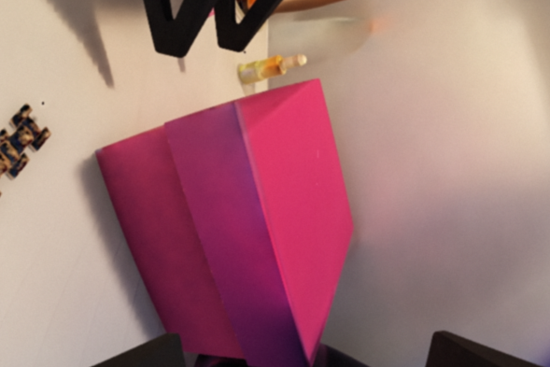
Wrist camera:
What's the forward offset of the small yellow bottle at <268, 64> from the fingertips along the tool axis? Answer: 20.8 centimetres
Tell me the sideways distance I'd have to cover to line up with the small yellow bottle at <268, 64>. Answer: left 2.1 centimetres
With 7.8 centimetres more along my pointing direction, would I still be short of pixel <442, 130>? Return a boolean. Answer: true
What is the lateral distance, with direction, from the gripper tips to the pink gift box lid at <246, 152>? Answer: left 1.8 centimetres
